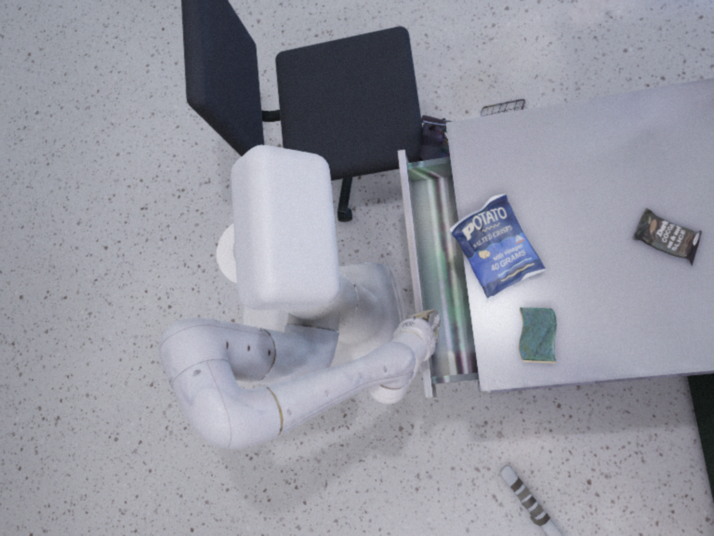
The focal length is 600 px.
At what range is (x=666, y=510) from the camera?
190.3cm

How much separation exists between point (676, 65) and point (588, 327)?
56.05 inches

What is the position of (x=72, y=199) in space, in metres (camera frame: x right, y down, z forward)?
(-1.202, -0.288, 2.539)

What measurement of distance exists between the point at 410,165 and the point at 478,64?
3.270 feet

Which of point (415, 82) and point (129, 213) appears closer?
point (415, 82)

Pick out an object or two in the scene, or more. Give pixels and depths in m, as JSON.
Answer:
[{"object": "power strip", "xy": [507, 470], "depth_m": 1.982}, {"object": "snack bar", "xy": [675, 242], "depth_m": 1.227}, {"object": "chip bag", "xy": [492, 234], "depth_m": 1.266}]

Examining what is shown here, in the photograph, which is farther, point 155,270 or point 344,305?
point 155,270

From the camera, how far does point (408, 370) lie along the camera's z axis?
1.169 meters

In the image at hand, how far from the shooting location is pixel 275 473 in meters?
2.158

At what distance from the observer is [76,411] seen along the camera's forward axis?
2350mm

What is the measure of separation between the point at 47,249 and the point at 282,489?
139.2 cm

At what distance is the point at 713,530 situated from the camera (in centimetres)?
186.8

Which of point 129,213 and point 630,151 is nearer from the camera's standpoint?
point 630,151

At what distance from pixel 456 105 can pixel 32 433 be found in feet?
6.849

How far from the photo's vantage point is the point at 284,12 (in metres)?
2.517

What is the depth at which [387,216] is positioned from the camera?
2.262 metres

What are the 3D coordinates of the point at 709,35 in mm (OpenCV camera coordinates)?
(1268, -834, 2162)

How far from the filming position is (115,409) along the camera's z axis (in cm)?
232.0
